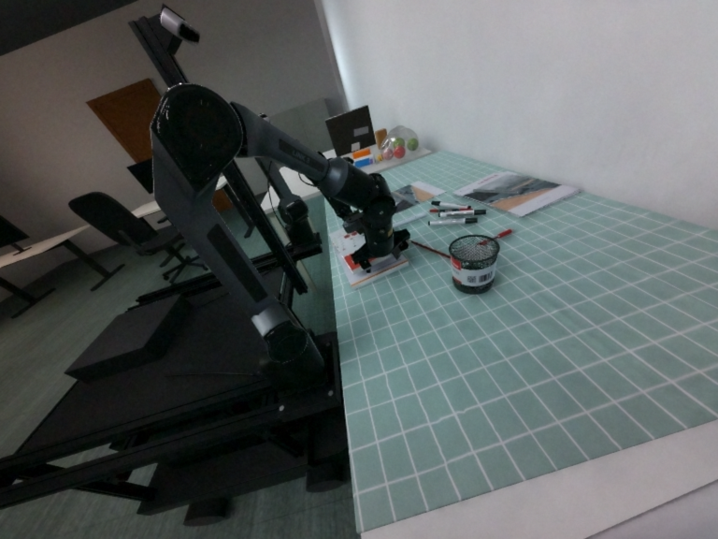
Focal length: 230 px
Query: Which one is less deep in the scene, the spot at pixel (275, 204) or the brochure at (417, 188)? Answer in JSON.
Result: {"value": "brochure at (417, 188)"}
Query: Give the 3D distance separating the black mesh pen holder at (472, 282) and the brochure at (417, 188). (Unit: centimetres) Answer in JSON.
Result: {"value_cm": 64.9}
Query: Give me the depth of the black mesh pen holder at (472, 282). (Unit: centimetres) Answer in JSON.
Result: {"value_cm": 46.9}
Query: Is it more than 42 cm from the camera to the spot at pixel (609, 107)? Answer in JSON.
Result: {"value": true}
Query: How far away does the spot at pixel (385, 225) sit from the point where this was shot, in centimetres? Answer in JSON.
Result: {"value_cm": 42.0}
Query: What is the depth value of the spot at pixel (432, 299), in centimetres? Answer in JSON.
Result: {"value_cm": 51.2}
Query: Roughly how far is the spot at pixel (460, 181) from the spot at pixel (275, 204) in the actual scene, in centimetres? Answer in JSON.
Result: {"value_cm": 103.6}
